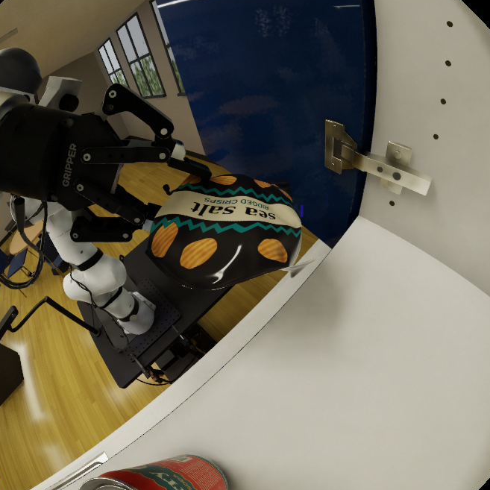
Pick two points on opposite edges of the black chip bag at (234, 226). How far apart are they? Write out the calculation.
Real size ≈ 11.0 cm
Edge pixels: (148, 240), (299, 217)
Size in pixels = √((299 - 148)² + (240 - 217)²) = 153 px
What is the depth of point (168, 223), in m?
0.163
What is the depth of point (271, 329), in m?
0.194
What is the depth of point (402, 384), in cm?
13.4
